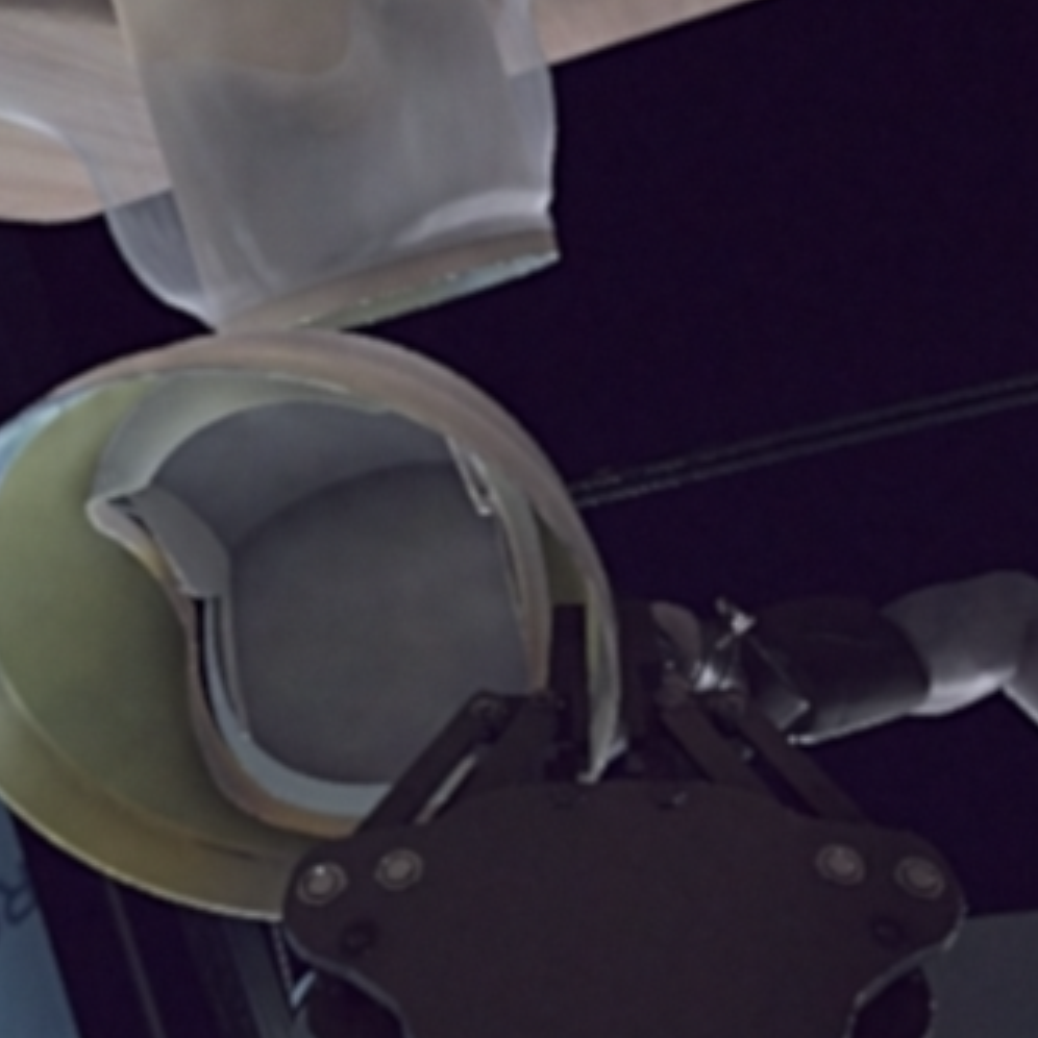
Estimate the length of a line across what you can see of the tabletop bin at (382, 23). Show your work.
True span: about 16.2 cm
Edge pixels: (47, 133), (546, 71)
Span in the image = sqrt((546 - 47)^2 + (133 - 71)^2) = 503 px
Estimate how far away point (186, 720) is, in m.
0.217
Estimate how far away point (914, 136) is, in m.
1.400
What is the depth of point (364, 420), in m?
0.225
